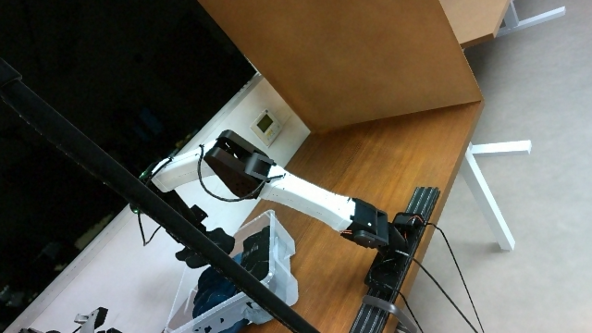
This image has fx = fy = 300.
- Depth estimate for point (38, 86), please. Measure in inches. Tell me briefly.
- 37.5 inches.
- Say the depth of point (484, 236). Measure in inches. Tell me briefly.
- Maybe 55.1 inches.
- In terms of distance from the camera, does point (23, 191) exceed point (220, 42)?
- no
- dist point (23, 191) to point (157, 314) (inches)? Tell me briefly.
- Best guess: 23.2 inches.
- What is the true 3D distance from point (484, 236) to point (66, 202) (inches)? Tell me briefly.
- My estimate is 66.1 inches.
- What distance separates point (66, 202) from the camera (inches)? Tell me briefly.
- Depth: 38.8 inches.
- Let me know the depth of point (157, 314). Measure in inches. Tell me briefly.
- Somewhere near 43.1 inches.
